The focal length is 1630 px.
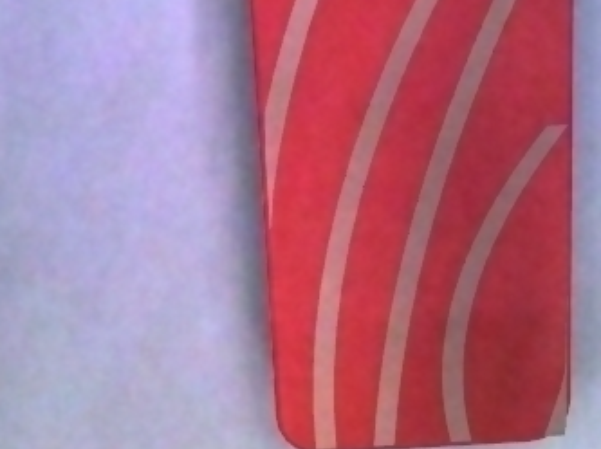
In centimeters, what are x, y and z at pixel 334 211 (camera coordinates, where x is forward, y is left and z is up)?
(13.9, -0.3, 0.1)

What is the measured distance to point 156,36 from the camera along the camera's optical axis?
0.478 feet

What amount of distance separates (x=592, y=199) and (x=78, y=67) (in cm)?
4.9

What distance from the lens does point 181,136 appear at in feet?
0.488

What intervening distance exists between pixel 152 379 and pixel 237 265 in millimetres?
14

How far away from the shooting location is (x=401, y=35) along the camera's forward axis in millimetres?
134

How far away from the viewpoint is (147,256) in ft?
0.501

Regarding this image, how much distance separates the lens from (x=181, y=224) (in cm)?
15.2

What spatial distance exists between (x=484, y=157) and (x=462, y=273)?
11 mm

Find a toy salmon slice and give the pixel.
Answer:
[448,217]

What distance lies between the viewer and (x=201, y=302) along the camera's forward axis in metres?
0.155

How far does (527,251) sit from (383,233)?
0.49 inches

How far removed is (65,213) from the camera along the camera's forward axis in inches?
5.94

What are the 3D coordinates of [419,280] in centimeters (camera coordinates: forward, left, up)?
(14.2, -1.0, -0.5)

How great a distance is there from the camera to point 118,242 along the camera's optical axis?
15.2cm
